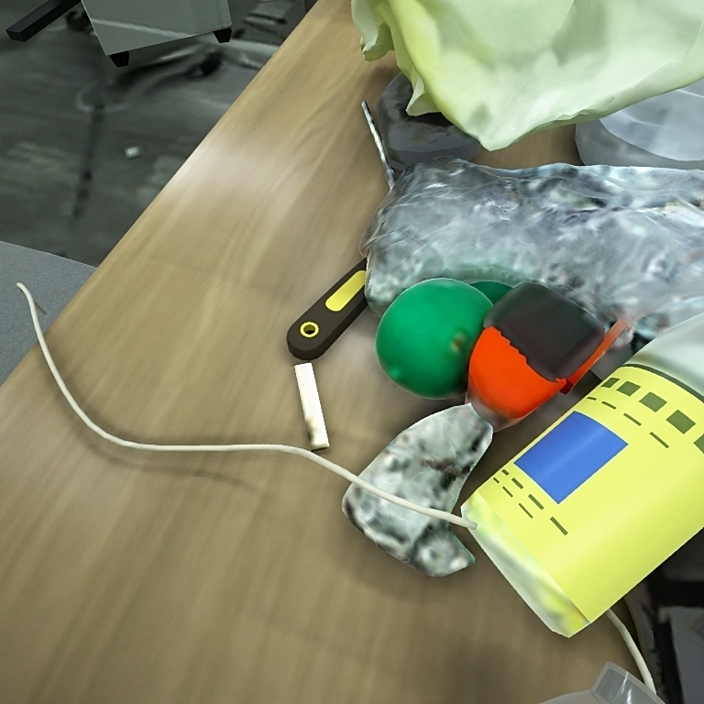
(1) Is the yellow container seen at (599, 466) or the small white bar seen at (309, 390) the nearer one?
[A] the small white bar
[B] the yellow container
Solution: [B] the yellow container
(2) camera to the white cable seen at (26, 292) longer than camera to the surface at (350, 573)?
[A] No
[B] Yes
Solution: [B] Yes
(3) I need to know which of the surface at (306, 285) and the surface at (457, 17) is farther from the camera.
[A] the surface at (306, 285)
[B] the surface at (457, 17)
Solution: [A] the surface at (306, 285)
